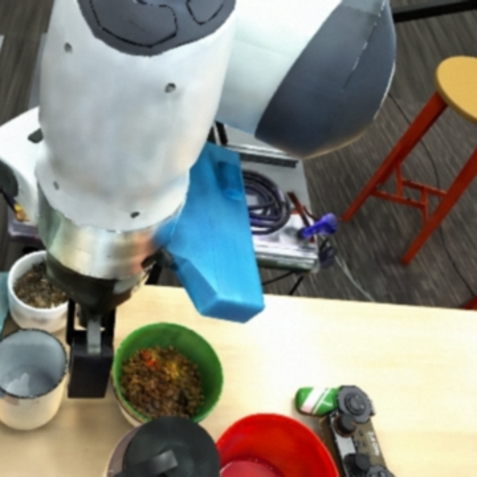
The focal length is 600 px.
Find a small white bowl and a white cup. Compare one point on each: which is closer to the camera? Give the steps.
Small white bowl: pixel (40, 316), depth ≈ 66.3 cm
White cup: pixel (25, 404), depth ≈ 56.8 cm
Compare the depths: 56.8 < 66.3
Closer: white cup
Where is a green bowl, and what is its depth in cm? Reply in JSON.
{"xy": [195, 354], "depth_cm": 69.1}
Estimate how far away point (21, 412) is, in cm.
58.4
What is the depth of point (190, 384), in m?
0.68
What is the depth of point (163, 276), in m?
1.98
